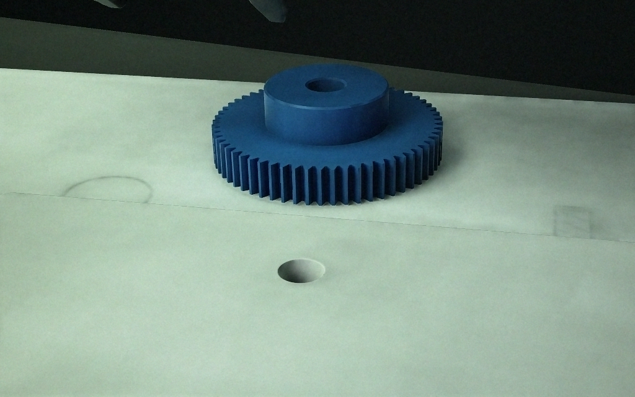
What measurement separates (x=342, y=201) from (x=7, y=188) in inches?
3.45

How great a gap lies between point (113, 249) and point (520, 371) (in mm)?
87

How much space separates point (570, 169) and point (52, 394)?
0.157 meters

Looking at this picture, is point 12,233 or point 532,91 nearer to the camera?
point 12,233

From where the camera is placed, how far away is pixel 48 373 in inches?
6.97

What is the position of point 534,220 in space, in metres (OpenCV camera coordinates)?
(0.052, 0.005, 0.251)

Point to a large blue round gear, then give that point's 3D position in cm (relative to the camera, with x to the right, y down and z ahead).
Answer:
(340, 147), at (0.6, -1.3, 26.7)

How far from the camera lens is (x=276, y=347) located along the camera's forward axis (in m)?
0.182

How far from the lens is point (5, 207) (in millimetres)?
232

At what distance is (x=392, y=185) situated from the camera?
263 millimetres

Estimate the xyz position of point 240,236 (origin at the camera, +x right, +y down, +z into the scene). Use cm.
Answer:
(-1.6, 0.8, 21.8)

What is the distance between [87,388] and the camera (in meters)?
0.173

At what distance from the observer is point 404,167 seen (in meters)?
0.263

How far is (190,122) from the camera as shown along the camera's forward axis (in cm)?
31.0

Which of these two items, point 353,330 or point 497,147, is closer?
point 353,330

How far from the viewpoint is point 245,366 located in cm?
17.8

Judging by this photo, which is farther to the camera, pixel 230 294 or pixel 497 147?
pixel 497 147

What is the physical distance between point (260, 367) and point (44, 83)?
0.637ft
